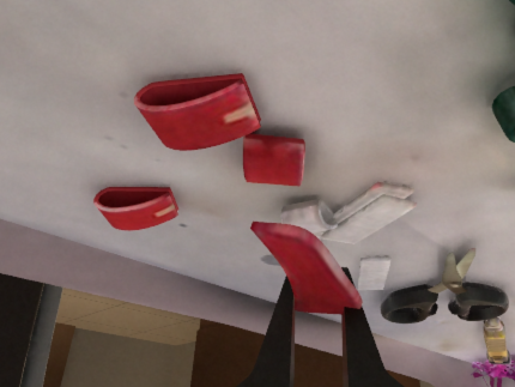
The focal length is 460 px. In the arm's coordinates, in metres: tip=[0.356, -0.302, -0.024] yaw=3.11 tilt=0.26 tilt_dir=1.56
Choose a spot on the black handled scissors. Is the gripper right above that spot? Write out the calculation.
Black handled scissors: pixel (405, 304)
Spot straight below the gripper: (317, 138)
Offset right in the picture ~ 0.049 m
Offset up in the picture ~ -0.144 m
Picture right, in the arm's axes = (cos(yaw), sin(yaw)) = (cos(3.11), sin(3.11)) = (-1.000, 0.032)
Picture up, in the arm's axes = (-sin(yaw), cos(yaw)) = (-0.032, -1.000)
Move = offset right * picture right + offset up * picture up = 0.049 * (-1.000, 0.032) + (-0.144) * (-0.032, -1.000) = (-0.044, 0.146) m
Goal = tip + move = (0.356, -0.302) + (-0.044, 0.146) = (0.312, -0.156) m
Distance to move = sqrt((-0.044)**2 + 0.146**2) = 0.152 m
Lined up (within 0.02 m)? 0.152 >= 0.02, so no
